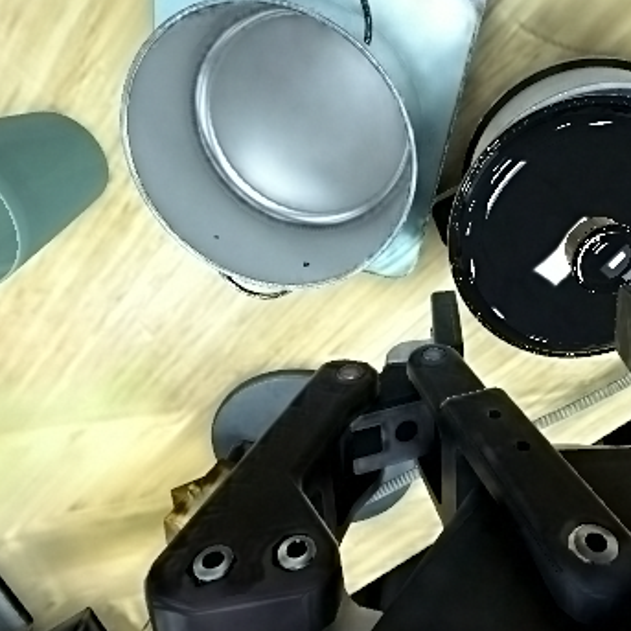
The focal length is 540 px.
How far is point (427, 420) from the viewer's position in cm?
11.9

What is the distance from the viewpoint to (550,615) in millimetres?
66

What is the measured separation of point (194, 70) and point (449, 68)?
0.388 ft

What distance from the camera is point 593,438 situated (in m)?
0.357

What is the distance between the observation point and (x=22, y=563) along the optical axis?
60.0 cm

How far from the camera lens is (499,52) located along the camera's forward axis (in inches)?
9.26

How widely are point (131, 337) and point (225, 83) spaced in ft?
0.677

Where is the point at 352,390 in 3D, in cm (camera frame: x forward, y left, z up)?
(11.2, -0.8, -1.4)

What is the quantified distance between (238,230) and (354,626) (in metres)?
0.214

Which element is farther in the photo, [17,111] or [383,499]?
[383,499]

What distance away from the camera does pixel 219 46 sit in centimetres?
24.6

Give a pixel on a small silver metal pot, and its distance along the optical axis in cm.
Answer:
(280,116), 25.8 cm

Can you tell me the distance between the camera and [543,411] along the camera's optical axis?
1.163 ft

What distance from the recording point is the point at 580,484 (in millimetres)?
74

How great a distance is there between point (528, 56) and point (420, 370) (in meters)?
0.197

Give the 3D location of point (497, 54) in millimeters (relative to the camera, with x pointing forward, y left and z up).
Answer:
(236, -88, 127)
